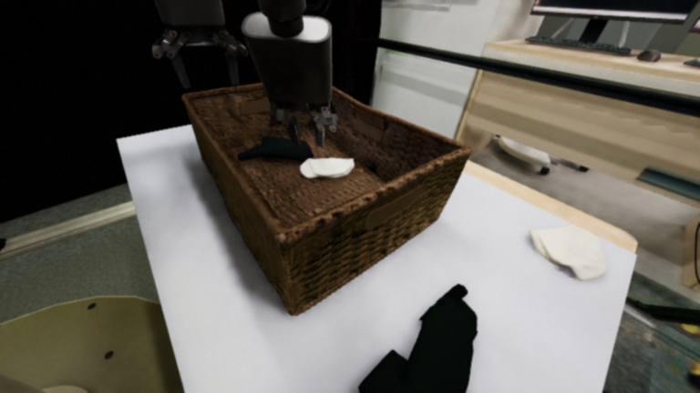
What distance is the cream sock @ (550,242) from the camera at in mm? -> 337 mm, roughly.
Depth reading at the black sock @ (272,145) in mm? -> Close to 491 mm.
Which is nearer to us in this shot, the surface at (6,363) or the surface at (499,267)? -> Looks like the surface at (499,267).
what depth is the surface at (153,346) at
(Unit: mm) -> Depth: 450 mm.
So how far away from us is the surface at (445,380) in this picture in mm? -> Roughly 201 mm.
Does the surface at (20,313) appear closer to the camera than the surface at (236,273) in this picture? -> Nope
